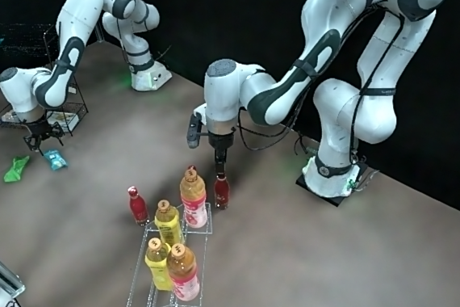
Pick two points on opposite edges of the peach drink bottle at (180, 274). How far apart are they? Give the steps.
Physical span ≈ 5.9 cm
Edges: (170, 277), (196, 271)
Apparent span = √((196 − 170)² + (277 − 271)²) = 27 px
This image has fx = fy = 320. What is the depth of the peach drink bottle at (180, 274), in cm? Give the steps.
Distance = focal length × physical span / apparent span = 320 × 5.9 / 27 = 69.9 cm
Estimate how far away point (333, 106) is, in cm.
91.2
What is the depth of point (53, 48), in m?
1.92
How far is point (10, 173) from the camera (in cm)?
129.1
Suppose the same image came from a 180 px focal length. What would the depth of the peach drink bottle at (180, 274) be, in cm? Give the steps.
Distance = focal length × physical span / apparent span = 180 × 5.9 / 27 = 39.3 cm
